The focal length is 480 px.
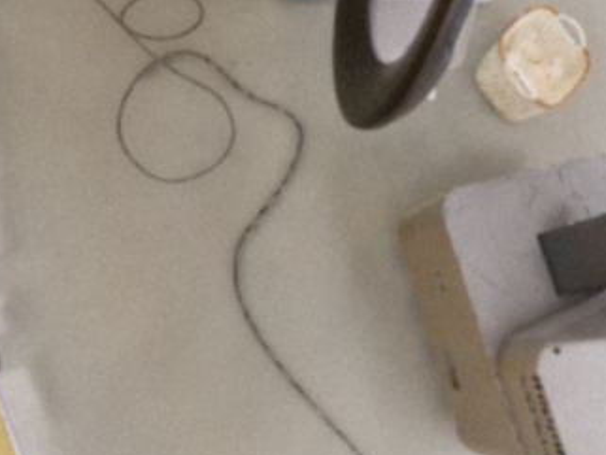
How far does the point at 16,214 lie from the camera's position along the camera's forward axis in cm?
89.9

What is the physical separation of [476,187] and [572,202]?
235 mm

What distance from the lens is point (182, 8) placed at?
1034mm

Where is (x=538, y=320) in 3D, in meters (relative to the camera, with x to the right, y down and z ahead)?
(0.422, 0.167, 0.790)

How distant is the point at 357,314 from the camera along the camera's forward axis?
982 millimetres

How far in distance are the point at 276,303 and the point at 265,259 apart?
0.274 ft

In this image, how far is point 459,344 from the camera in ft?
2.732

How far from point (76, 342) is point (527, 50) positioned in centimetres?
110.0

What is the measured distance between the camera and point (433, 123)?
3.682ft

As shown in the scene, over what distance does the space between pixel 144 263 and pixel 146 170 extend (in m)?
0.159

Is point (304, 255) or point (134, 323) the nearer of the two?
point (134, 323)

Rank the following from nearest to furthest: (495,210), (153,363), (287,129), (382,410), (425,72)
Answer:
(425,72) → (495,210) → (153,363) → (382,410) → (287,129)

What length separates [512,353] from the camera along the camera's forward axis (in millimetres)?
717

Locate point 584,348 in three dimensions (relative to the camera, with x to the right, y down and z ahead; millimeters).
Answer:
(412, 180, 635)

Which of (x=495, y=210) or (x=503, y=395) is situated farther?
(x=495, y=210)

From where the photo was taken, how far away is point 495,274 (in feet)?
2.589

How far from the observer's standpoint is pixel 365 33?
73.9 centimetres
